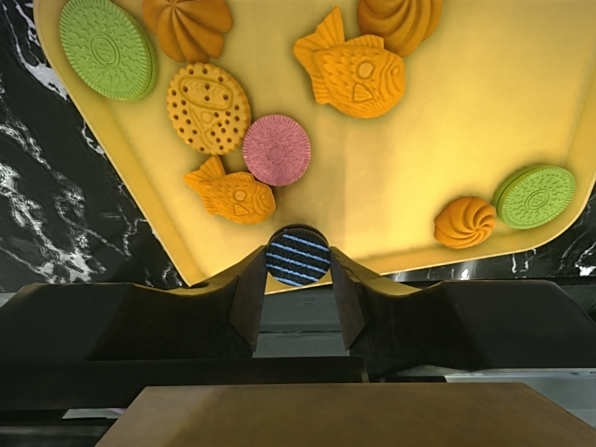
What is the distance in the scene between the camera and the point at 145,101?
13.0 centimetres

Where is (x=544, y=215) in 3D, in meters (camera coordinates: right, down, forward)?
(0.179, -0.006, 0.147)

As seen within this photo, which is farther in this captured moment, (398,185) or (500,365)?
(398,185)

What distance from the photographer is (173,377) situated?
27 millimetres

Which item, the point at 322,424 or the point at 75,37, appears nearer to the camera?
the point at 322,424

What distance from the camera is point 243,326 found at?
0.09m

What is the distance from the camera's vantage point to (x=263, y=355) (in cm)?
23.7

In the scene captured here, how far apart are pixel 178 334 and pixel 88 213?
0.19 metres

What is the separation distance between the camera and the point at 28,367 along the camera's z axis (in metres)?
0.03

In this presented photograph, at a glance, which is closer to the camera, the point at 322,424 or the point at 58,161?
the point at 322,424

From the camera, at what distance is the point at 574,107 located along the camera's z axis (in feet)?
0.41

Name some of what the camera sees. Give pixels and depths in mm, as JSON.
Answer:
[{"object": "green round cookie", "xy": [111, 51], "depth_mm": 112}, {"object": "pink round cookie", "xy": [284, 148], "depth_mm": 132}, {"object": "orange fish-shaped cookie", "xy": [351, 69], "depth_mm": 107}, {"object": "orange round cookie", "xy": [220, 111], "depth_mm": 121}, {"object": "black round cookie", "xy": [297, 245], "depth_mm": 134}, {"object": "orange swirl cookie", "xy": [457, 223], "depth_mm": 144}]

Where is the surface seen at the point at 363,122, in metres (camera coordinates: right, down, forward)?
(0.043, -0.066, 0.132)

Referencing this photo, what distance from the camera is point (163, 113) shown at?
13.3 cm

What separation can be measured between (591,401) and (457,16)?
0.49 meters

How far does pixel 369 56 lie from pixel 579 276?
28.6cm

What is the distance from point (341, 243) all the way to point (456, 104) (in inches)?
4.70

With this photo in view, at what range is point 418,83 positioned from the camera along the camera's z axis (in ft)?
0.40
